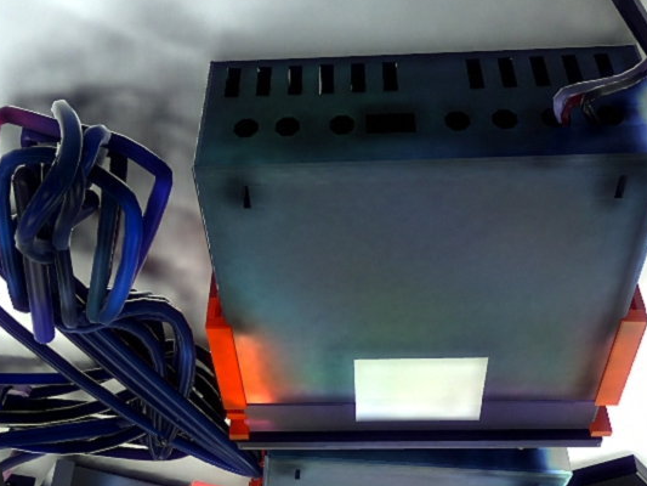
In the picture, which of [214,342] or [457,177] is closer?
[457,177]

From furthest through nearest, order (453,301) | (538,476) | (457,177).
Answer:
(538,476), (453,301), (457,177)

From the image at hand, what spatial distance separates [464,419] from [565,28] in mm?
81

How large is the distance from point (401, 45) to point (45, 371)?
135 millimetres

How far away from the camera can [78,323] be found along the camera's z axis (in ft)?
0.584

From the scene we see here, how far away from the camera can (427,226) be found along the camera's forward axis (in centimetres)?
14.0

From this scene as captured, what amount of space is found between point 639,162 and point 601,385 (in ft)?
0.191

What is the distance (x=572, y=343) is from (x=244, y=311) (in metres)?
0.060

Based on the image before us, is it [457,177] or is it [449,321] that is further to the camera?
[449,321]

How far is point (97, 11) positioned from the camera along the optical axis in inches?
5.58

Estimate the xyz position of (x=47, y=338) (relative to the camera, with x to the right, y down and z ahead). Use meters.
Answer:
(-0.057, 0.020, 0.177)

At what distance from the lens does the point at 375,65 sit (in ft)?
0.477

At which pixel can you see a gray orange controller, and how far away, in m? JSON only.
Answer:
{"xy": [503, 292], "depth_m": 0.151}

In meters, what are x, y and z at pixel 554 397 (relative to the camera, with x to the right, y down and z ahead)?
(0.046, 0.031, 0.175)

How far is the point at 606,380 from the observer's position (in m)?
0.170

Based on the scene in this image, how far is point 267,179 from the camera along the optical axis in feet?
0.434

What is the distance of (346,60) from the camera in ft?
0.482

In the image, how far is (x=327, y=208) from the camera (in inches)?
5.38
